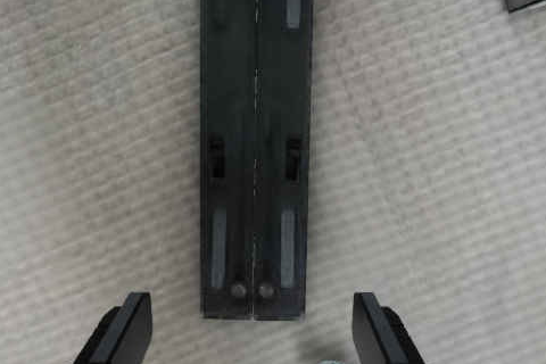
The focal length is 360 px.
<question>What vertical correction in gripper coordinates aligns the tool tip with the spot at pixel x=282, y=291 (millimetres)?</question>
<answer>Down: 28 millimetres</answer>
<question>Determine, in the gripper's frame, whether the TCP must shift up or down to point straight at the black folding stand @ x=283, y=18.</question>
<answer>Up</answer>
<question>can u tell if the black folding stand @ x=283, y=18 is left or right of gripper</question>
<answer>Right</answer>
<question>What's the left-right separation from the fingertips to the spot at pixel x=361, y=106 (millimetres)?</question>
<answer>Right: 63 millimetres</answer>
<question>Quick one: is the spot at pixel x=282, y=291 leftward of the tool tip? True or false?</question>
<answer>False</answer>
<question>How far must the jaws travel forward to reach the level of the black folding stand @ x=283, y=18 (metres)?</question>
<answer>0.073 metres</answer>
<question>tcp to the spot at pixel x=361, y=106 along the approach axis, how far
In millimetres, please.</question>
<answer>85 millimetres</answer>
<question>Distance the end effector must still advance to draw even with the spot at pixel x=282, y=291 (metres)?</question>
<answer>0.050 metres</answer>
